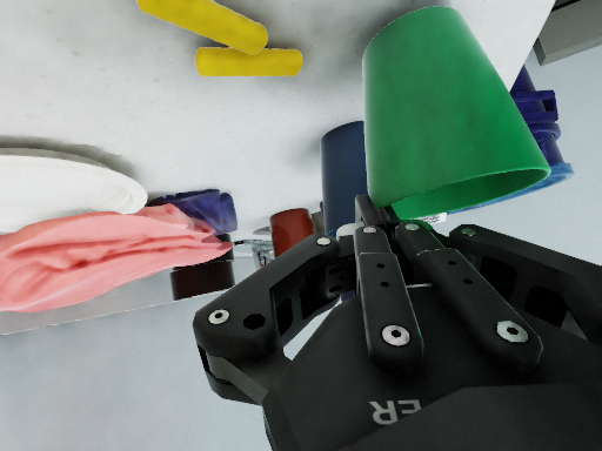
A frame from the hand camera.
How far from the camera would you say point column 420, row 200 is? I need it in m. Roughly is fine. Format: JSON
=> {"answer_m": 0.20}
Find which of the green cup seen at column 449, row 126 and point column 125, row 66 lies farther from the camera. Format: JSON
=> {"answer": "point column 125, row 66"}
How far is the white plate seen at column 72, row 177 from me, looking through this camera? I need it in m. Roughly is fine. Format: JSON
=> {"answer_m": 0.26}
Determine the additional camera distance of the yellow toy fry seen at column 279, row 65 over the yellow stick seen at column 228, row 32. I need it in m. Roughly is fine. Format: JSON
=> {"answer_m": 0.03}
